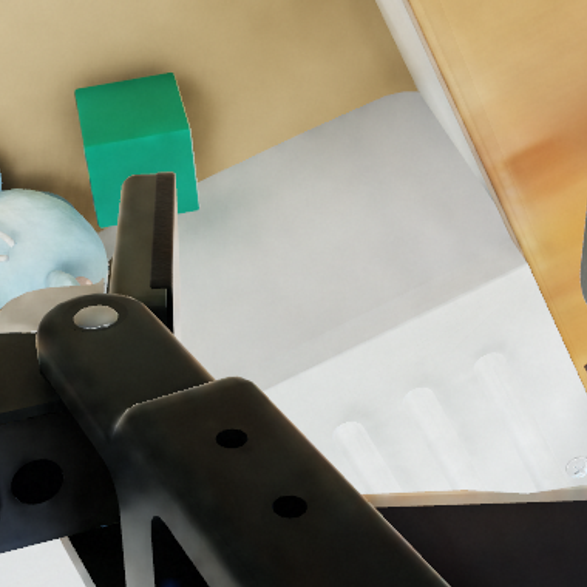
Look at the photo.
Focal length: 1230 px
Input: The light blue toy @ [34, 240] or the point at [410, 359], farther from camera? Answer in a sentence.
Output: Looking at the light blue toy @ [34, 240] and the point at [410, 359], the one further back is the light blue toy @ [34, 240].
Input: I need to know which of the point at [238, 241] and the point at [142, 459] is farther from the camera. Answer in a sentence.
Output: Of the point at [238, 241] and the point at [142, 459], the more remote from the camera is the point at [238, 241].
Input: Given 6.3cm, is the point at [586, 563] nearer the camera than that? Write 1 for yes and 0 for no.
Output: 0
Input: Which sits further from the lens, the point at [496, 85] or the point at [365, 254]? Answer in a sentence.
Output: Comparing the point at [365, 254] with the point at [496, 85], the object at greater depth is the point at [365, 254].
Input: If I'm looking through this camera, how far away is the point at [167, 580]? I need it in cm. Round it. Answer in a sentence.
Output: From the lens, the point at [167, 580] is about 10cm away.
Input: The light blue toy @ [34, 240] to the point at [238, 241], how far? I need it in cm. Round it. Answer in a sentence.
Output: The actual distance between the light blue toy @ [34, 240] and the point at [238, 241] is close to 6cm.
